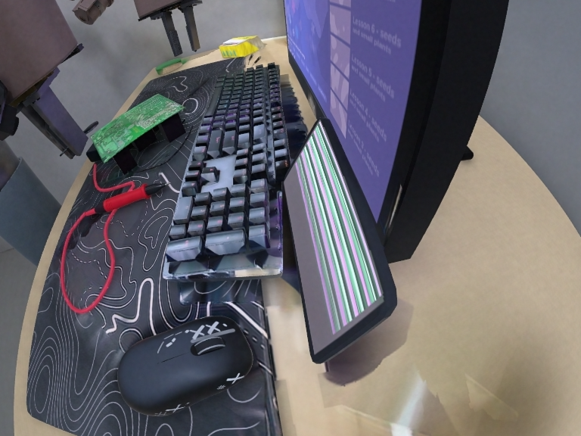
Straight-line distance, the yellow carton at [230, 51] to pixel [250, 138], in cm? 50.2 cm
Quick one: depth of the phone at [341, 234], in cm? 15.3 cm
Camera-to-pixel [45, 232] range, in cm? 41.6 cm
